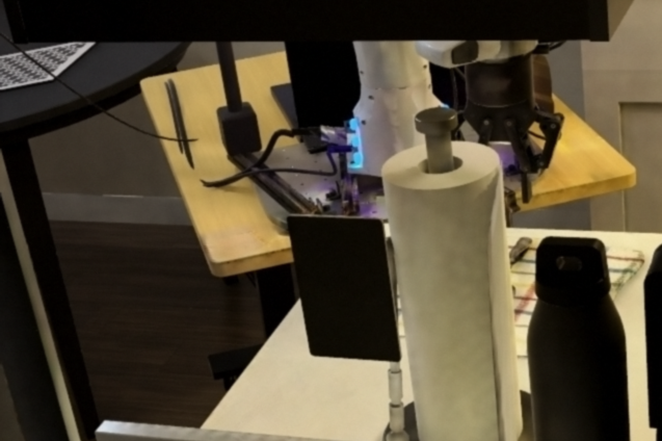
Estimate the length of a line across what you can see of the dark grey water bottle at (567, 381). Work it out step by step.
Real span ≈ 8.0 cm
Edge pixels: (530, 383), (627, 379)
Span in pixels = sqrt((627 - 530)^2 + (383 - 379)^2) = 97 px
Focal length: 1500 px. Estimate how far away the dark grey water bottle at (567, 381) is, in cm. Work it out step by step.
Distance from the camera = focal length * real span / span in pixels = 1500 * 8.0 / 97 = 123.7 cm
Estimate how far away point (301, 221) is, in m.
1.145
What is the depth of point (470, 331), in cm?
132.3
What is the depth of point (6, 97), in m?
3.005
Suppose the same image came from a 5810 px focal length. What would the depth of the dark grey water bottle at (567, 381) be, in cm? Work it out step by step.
Distance from the camera = focal length * real span / span in pixels = 5810 * 8.0 / 97 = 479.2 cm
